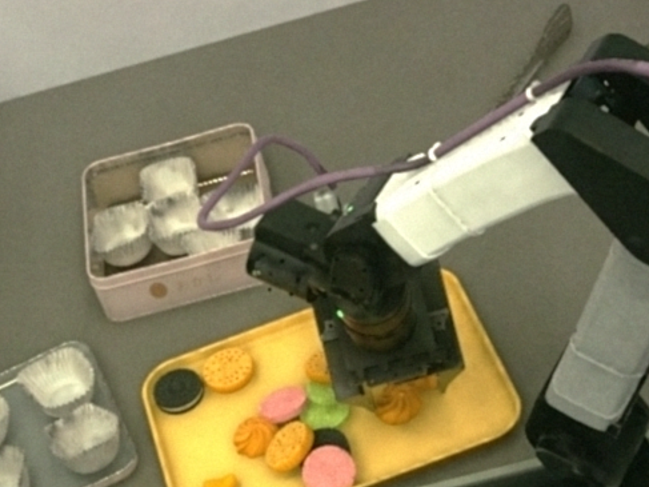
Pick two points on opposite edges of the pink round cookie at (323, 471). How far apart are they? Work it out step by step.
Physical size ≈ 4.4 cm
Edges: (304, 479), (353, 461)
Apparent size = √((353 - 304)² + (479 - 461)²) = 52 px
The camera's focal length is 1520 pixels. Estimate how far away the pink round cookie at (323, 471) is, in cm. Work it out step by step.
Distance from the camera = focal length · physical size / apparent size = 1520 · 4.4 / 52 = 128.6 cm
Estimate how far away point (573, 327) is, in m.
1.344
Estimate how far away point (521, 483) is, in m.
1.263
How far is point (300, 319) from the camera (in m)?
1.412
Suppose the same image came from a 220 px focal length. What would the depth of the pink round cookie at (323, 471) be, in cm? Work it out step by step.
Distance from the camera = focal length · physical size / apparent size = 220 · 4.4 / 52 = 18.6 cm
